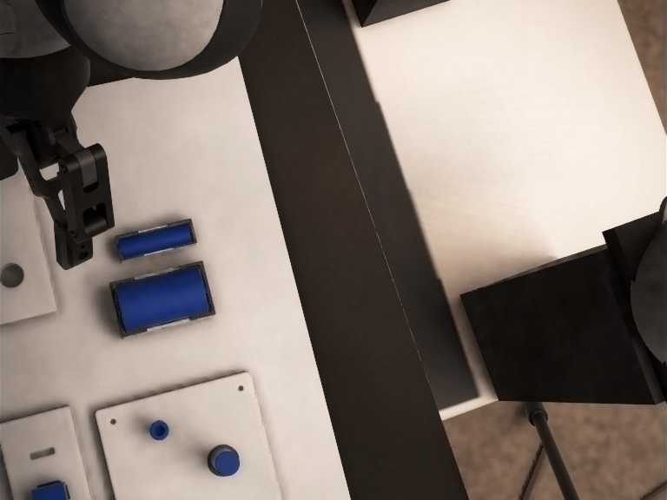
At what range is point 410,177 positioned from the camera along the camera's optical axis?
146.4 centimetres

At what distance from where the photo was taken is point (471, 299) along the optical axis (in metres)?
1.41

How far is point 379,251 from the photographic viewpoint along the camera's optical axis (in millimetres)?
856

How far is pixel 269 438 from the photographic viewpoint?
2.692 ft

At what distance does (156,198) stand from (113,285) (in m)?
0.07

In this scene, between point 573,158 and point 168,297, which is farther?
point 573,158

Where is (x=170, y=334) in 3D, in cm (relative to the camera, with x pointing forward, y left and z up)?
(81.8, 11.5, -6.0)

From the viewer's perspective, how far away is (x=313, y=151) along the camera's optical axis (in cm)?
85.8

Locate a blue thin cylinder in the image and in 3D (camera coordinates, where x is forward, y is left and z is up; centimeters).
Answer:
[155,241], at (81.0, 12.4, 0.6)

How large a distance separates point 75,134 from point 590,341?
1.964 ft

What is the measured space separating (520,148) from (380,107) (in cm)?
18.9

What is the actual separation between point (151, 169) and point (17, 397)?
0.18 m

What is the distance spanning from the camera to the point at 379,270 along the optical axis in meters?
0.85

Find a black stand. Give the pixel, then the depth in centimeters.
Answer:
(557,463), 153.1 centimeters

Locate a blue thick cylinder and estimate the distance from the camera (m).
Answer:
(176, 299), 0.789 m

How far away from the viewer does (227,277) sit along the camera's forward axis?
83.0 cm

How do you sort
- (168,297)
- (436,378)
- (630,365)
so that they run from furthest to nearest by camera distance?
(436,378) → (630,365) → (168,297)

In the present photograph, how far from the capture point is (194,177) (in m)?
0.83

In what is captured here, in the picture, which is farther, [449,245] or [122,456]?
[449,245]

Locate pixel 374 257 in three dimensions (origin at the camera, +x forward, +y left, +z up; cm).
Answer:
(85.5, -3.0, -0.5)
